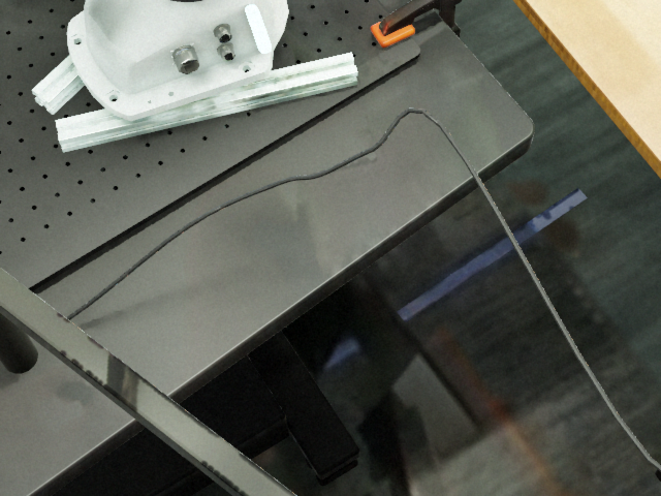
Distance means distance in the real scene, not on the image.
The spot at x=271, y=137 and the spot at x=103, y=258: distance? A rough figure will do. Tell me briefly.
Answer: ~0.2 m
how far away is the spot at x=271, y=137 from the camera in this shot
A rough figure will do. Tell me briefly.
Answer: Roughly 1.3 m.
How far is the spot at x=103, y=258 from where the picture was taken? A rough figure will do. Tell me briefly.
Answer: It's about 1.3 m away.
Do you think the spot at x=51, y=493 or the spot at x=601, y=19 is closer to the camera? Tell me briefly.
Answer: Should be the spot at x=51, y=493.
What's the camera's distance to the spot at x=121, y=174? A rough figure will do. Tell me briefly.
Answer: I'd say 1.3 m.
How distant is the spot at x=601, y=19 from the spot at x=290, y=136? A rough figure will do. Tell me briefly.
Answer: 0.4 m or so.
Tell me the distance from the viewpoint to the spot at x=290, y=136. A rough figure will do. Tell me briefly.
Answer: 1.3 m.
